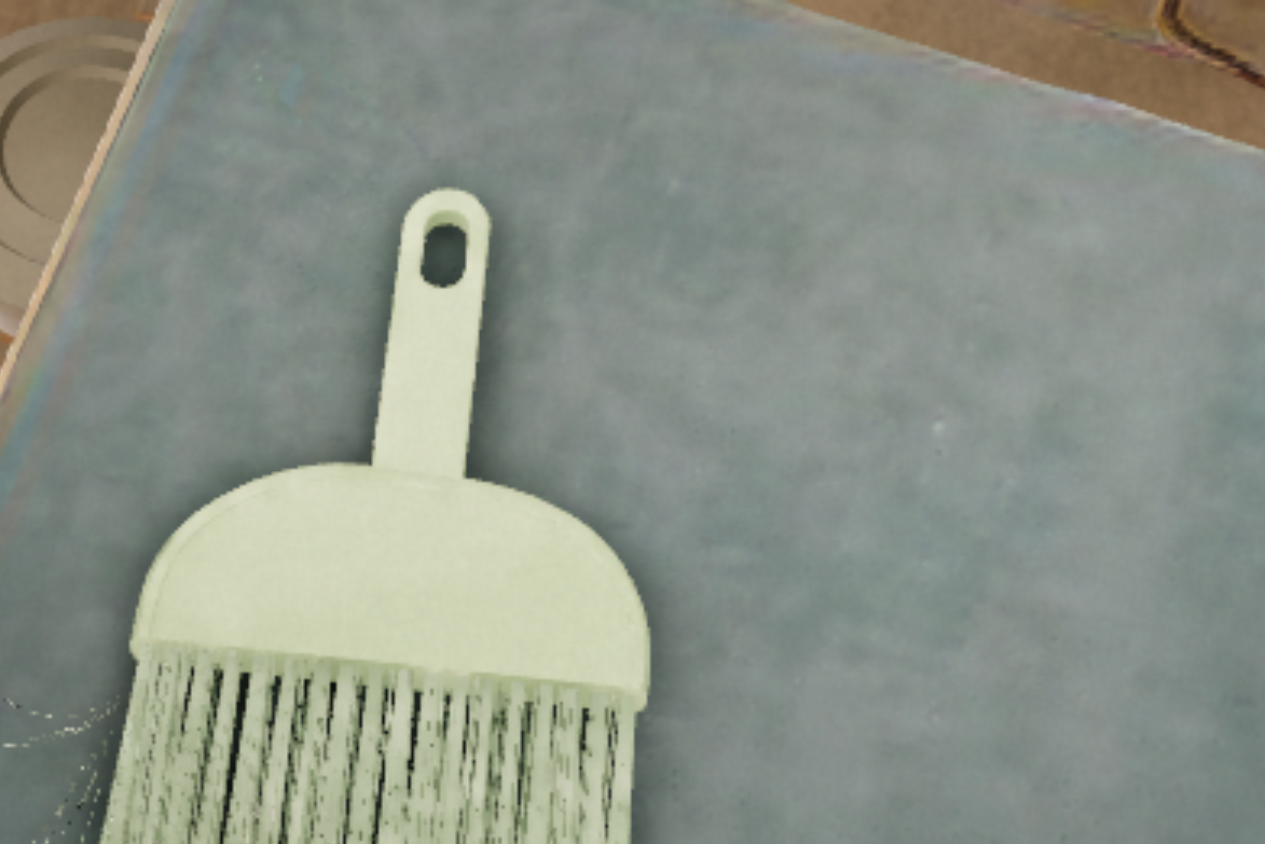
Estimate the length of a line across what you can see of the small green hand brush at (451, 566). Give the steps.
Physical size ≈ 11.2 cm
Endpoints: (168, 537), (633, 586)
Size in the image = √((633 − 168)² + (586 − 537)²) = 468 px
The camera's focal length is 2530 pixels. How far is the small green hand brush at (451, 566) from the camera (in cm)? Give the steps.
Distance = focal length × physical size / size in the image = 2530 × 11.2 / 468 = 60.5 cm
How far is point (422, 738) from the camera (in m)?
0.594
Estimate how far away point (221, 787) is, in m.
0.586
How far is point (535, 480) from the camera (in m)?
0.636
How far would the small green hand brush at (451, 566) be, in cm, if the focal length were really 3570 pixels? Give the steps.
Distance = focal length × physical size / size in the image = 3570 × 11.2 / 468 = 85.4 cm
